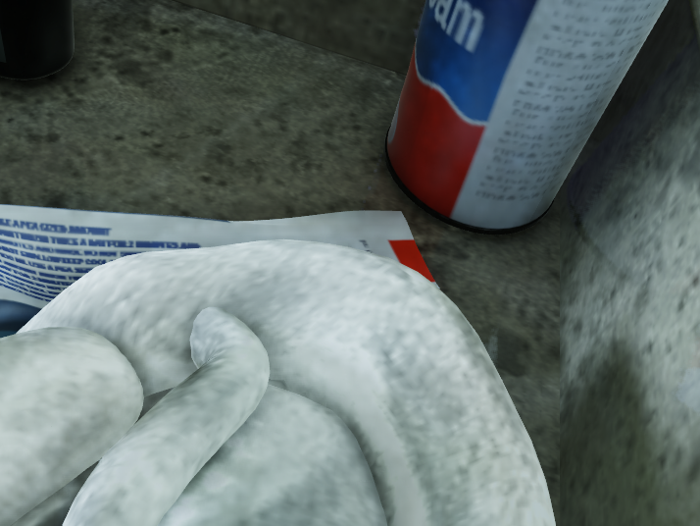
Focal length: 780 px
Distance of the surface at [313, 289] from the lens, in centimeters?

15.7

How far away from the viewer does the surface at [145, 367] sit, in centimeters?

14.7

Camera distance of the surface at [474, 200], in centimeters?

23.4

Find the distance between the surface at [39, 285] and the camera. Answer in centimeters.

18.1

How far are the surface at [39, 285] and the surface at [474, 200] from each other, in centimeters?

12.3

Please tell me the depth of the surface at [478, 522] as seen from the camera. Answer in centimeters.

12.9

